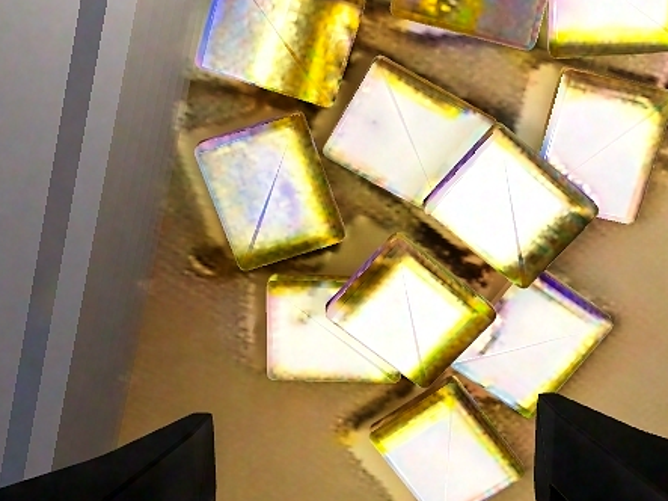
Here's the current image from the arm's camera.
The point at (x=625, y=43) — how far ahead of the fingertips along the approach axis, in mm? approx. 115 millimeters
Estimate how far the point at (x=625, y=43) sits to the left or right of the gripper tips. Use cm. right by 5.4 centimeters
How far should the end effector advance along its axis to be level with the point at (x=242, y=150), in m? approx. 0.115 meters
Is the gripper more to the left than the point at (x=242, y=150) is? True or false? false
